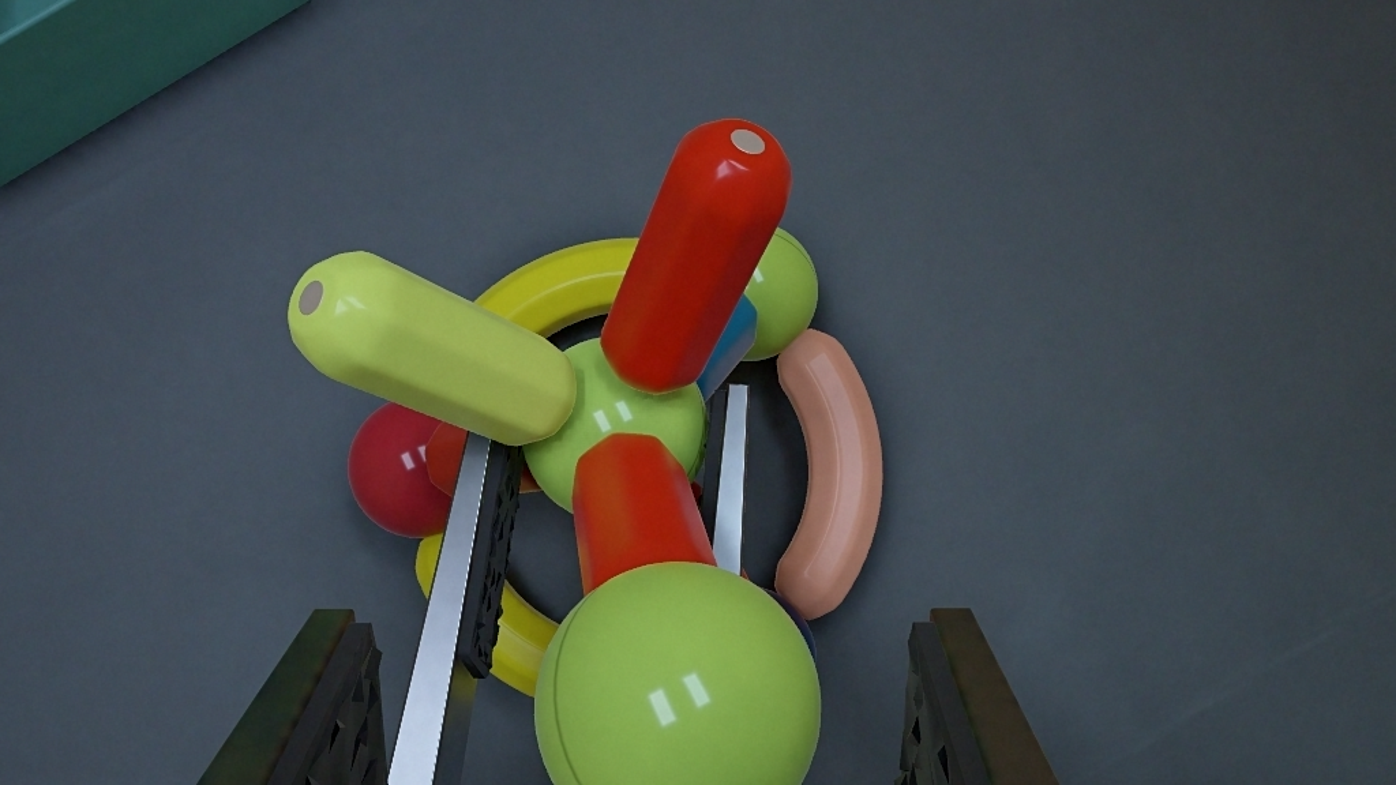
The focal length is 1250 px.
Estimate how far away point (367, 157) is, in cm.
33.2
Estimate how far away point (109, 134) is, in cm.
33.4
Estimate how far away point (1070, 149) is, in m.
0.330
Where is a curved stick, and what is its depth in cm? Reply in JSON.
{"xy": [821, 583], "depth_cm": 28.7}
